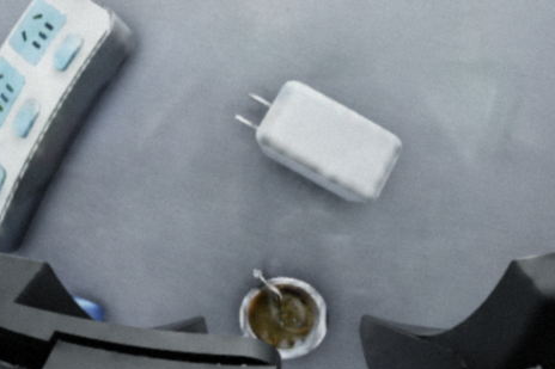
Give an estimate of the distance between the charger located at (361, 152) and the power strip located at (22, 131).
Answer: approx. 17.0 centimetres
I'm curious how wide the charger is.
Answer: approx. 5.3 centimetres
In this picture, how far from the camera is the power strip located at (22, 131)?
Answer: approx. 15.1 centimetres
